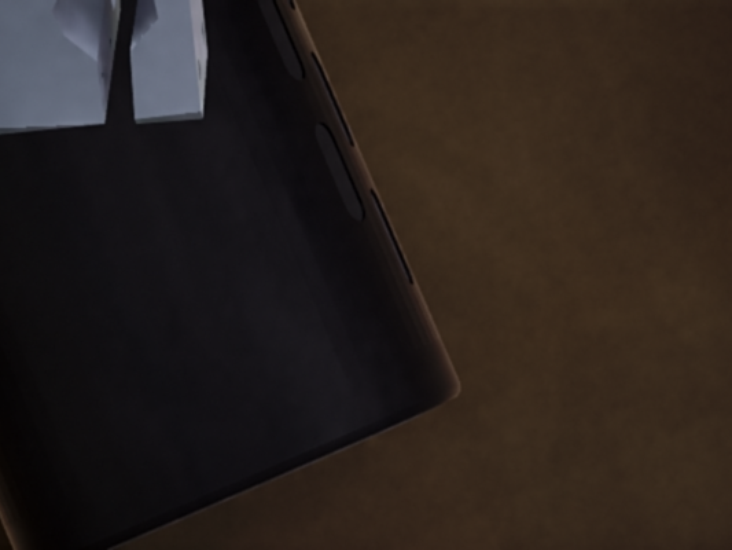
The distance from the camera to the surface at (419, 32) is 22 inches.
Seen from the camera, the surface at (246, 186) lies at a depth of 18 inches.
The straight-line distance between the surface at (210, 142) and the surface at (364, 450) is 4 inches.
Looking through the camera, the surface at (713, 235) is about 22 inches away.
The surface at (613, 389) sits 22 inches from the camera.
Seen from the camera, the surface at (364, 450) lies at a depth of 22 inches.
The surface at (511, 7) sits 22 inches from the camera.
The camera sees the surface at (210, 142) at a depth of 18 inches.
